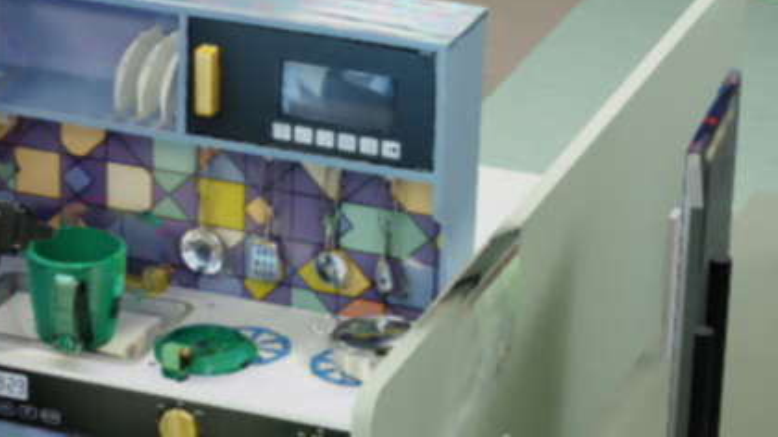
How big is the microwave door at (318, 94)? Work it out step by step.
Physical span ~ 24.4 cm
Edge pixels: (189, 75), (435, 112)
Span in pixels = sqrt((435 - 189)**2 + (112 - 75)**2) = 249 px
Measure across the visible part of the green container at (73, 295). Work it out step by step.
Physical span ~ 9.3 cm
Edge pixels: (29, 289), (124, 289)
Span in pixels = 124 - 29 = 95 px
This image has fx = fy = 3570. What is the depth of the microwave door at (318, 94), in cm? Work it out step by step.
Depth = focal length * physical span / span in pixels = 3570 * 24.4 / 249 = 349.8 cm
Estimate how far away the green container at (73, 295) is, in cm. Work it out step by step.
Depth = focal length * physical span / span in pixels = 3570 * 9.3 / 95 = 349.5 cm
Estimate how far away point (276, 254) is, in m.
3.598
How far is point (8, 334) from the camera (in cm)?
356.9
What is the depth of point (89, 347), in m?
3.528
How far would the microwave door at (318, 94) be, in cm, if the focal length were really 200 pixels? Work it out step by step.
Depth = focal length * physical span / span in pixels = 200 * 24.4 / 249 = 19.6 cm
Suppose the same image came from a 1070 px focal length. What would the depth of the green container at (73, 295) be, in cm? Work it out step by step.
Depth = focal length * physical span / span in pixels = 1070 * 9.3 / 95 = 104.7 cm
